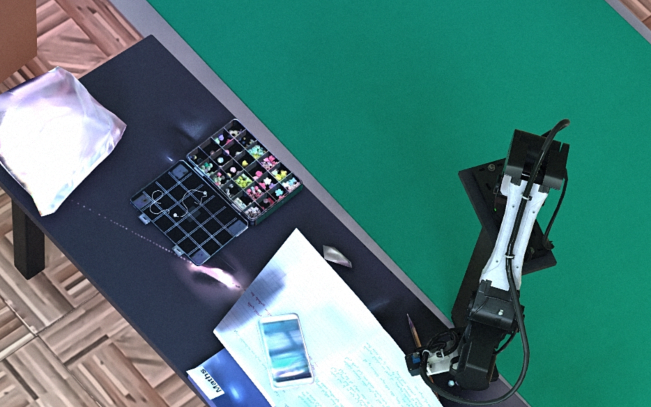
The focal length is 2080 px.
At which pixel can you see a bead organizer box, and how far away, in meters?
[206, 219], 3.629 meters

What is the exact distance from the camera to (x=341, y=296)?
354.3 centimetres

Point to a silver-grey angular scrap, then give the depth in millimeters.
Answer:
(337, 258), 3607 millimeters

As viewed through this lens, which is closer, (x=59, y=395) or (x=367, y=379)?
(x=367, y=379)

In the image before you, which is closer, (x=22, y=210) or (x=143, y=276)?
(x=143, y=276)

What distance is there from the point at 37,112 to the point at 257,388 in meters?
0.615

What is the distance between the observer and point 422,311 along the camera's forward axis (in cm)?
358.9

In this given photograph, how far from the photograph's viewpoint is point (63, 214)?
3.605 meters

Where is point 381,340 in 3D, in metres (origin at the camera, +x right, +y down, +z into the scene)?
(0.094, 0.230, 3.507)

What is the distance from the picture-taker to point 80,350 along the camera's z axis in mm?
3963

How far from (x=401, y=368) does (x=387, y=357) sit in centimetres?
3.0

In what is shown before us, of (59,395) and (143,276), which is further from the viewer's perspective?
(59,395)

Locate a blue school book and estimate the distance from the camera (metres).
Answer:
[240,396], 3.448 metres

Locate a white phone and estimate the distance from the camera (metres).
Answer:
[280, 358], 3.466 metres

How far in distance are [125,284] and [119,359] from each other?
443mm

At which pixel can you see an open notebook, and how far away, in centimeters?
[346, 361], 348.1 centimeters

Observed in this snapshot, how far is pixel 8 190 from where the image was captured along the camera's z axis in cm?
362.1

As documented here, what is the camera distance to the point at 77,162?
358.0cm

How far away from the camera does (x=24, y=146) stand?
3.554m

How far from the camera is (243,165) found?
3.684m

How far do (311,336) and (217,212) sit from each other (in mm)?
300

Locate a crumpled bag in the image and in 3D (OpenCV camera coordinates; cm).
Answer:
(47,123), at (-47.8, -13.7, 357.8)

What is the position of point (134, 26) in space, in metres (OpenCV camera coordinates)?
(-0.397, -0.368, 4.323)
